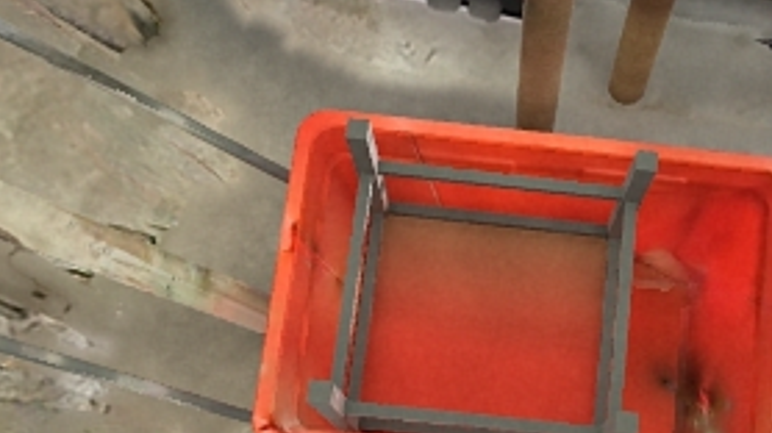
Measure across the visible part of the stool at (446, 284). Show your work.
Actual size: about 37.0 cm
Edges: (347, 274), (629, 305)
Size in pixels = sqrt((629 - 347)^2 + (305 - 274)^2) = 284 px
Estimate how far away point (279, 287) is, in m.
1.457
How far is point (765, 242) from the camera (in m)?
1.568
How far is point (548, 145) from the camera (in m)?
1.523
